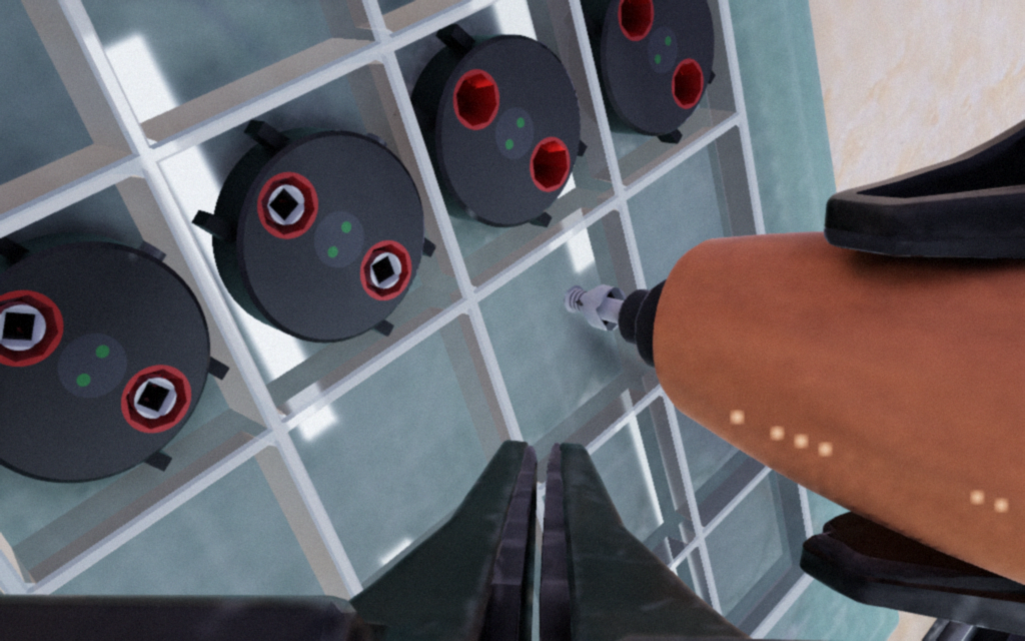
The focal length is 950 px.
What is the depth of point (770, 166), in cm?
32.2
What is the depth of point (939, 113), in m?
0.396
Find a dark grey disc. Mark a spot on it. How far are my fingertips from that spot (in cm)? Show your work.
Where the fingertips would meet: pixel (539, 429), depth ≈ 14.4 cm
Dark grey disc: pixel (498, 163), depth ≈ 22.4 cm
Ahead = object depth - fingertip depth = 22.4 - 14.4 = 8.0 cm
Right of the fingertips ≈ -0.7 cm
Down from the fingertips ≈ -5.3 cm
Straight-line distance = √(ahead² + right² + down²) = √(8.0² + (-0.7)² + (-5.3)²) = 9.6 cm
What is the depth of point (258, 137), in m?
0.190
